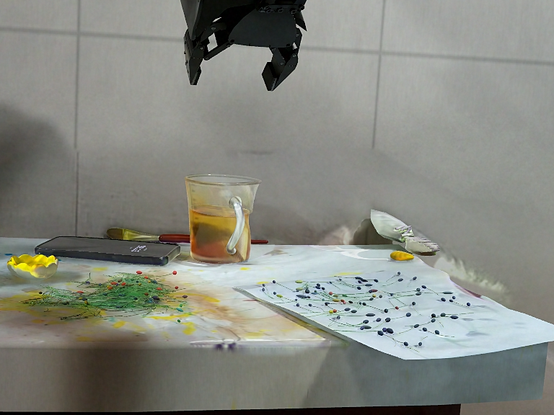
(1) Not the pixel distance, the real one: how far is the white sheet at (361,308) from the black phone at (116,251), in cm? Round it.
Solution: 33cm
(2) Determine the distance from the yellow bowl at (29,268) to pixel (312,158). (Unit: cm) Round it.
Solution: 43cm
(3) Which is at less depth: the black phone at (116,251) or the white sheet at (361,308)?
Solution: the white sheet
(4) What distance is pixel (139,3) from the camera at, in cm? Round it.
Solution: 113cm
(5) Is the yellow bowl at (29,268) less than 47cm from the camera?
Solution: no
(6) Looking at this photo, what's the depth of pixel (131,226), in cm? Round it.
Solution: 117cm
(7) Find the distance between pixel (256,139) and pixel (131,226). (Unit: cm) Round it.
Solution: 20cm
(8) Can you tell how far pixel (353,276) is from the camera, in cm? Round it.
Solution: 101cm
